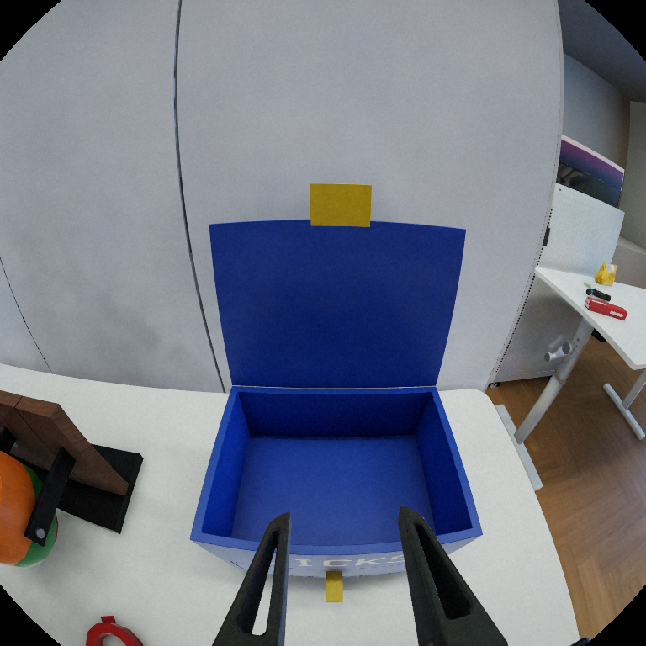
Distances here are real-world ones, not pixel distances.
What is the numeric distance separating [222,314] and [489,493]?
0.33m

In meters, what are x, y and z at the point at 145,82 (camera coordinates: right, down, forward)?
(-0.170, -0.231, 0.168)

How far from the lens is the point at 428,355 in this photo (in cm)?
20.3

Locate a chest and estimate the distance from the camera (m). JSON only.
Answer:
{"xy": [346, 277], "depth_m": 0.178}

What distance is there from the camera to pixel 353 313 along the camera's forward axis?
18.9 centimetres

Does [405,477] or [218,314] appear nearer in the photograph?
[405,477]

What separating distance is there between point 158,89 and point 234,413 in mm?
303

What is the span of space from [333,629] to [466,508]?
0.17 m

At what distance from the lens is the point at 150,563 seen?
0.17 meters

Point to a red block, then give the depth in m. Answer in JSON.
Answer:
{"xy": [616, 311], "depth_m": 0.583}

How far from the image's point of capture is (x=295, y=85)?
18.9 cm

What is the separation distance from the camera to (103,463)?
200 mm

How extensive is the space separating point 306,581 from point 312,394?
0.18 metres

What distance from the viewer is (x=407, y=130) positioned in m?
0.21

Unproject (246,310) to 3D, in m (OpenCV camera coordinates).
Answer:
(-0.051, -0.008, 0.188)

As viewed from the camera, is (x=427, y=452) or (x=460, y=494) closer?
(x=460, y=494)

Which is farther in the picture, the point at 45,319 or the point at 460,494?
the point at 45,319

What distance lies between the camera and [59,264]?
0.878 feet

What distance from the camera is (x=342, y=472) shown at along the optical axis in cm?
21.4
